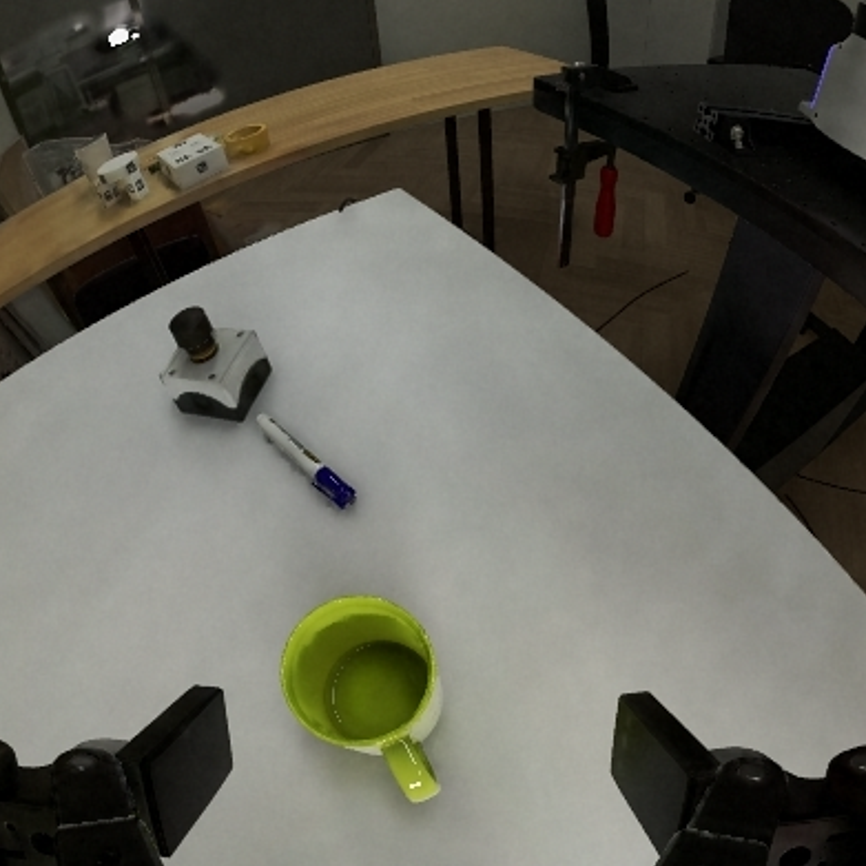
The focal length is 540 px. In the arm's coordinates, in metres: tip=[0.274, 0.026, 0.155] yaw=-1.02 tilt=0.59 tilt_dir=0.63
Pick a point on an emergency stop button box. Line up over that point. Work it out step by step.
Emergency stop button box: at (220, 375)
Where the gripper would land: (452, 759)
Offset right in the image ≈ -0.202 m
Offset up in the image ≈ 0.304 m
Image right, in the arm's axes = (cos(yaw), sin(yaw)) = (cos(-1.02), sin(-1.02)) = (0.523, -0.852)
Image up, in the arm's axes = (-sin(yaw), cos(yaw)) = (0.852, 0.523)
Move = offset right × image right + offset up × image up = -0.202 × (0.523, -0.852) + 0.304 × (0.852, 0.523) = (0.153, 0.331) m
New position = tip + move = (0.274, 0.026) + (0.153, 0.331) = (0.427, 0.357) m
Distance to move = √(0.153² + 0.331²) = 0.365 m
Lined up before moving (within 0.02 m)? 0.365 ≥ 0.02, so no
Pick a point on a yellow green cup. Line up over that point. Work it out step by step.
Yellow green cup: at (379, 707)
Where the gripper would land: (452, 759)
Offset right in the image ≈ -0.049 m
Offset up in the image ≈ 0.036 m
Image right, in the arm's axes = (cos(yaw), sin(yaw)) = (cos(-1.02), sin(-1.02)) = (0.523, -0.852)
Image up, in the arm's axes = (-sin(yaw), cos(yaw)) = (0.852, 0.523)
Move = offset right × image right + offset up × image up = -0.049 × (0.523, -0.852) + 0.036 × (0.852, 0.523) = (0.005, 0.061) m
New position = tip + move = (0.274, 0.026) + (0.005, 0.061) = (0.279, 0.087) m
Distance to move = √(0.005² + 0.061²) = 0.061 m
Lined up before moving (within 0.02 m)? 0.061 ≥ 0.02, so no
